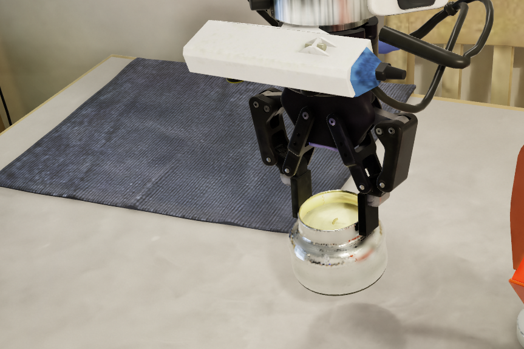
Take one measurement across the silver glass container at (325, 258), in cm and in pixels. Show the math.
Physical span ≈ 9.1 cm
Edges: (335, 190), (338, 296)
Apparent span = √((338 − 335)² + (296 − 190)²) = 106 px
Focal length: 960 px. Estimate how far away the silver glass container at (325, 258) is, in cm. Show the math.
Distance = focal length × physical span ÷ apparent span = 960 × 9.1 ÷ 106 = 82.4 cm
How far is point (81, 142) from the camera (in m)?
1.187
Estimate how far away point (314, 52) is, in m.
0.623
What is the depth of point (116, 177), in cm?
110.5
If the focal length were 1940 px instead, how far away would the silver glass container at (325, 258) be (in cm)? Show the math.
Distance = focal length × physical span ÷ apparent span = 1940 × 9.1 ÷ 106 = 166.5 cm
